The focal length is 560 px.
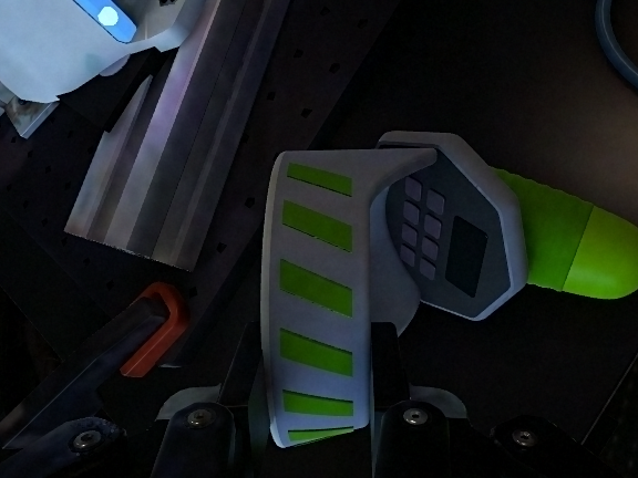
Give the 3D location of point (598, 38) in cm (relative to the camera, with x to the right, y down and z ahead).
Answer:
(11.2, -8.1, 21.6)

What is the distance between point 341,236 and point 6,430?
0.210 metres

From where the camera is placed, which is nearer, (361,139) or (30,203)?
(361,139)

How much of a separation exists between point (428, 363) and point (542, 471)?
13.2cm

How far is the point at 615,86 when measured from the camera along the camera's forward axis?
0.211 meters

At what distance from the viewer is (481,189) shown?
0.158 meters

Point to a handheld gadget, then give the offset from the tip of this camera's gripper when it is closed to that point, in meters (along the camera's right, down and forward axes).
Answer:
[465,252], offset (0.046, -0.025, 0.029)

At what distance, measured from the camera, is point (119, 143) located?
0.258 metres

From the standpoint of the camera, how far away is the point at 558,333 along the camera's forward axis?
0.643ft

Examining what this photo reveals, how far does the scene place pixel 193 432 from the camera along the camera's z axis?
9.8cm

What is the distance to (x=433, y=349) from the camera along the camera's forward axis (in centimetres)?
21.7

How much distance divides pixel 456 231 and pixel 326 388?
70 millimetres

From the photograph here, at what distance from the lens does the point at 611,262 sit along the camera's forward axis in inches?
6.39

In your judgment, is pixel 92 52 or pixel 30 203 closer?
pixel 92 52

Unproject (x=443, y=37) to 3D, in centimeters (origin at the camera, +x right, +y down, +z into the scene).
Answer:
(5.8, -9.4, 25.6)

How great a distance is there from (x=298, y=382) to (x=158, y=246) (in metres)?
0.153

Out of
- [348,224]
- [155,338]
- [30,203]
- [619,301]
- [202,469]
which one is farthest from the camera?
[30,203]

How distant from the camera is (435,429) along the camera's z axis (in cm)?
9.5
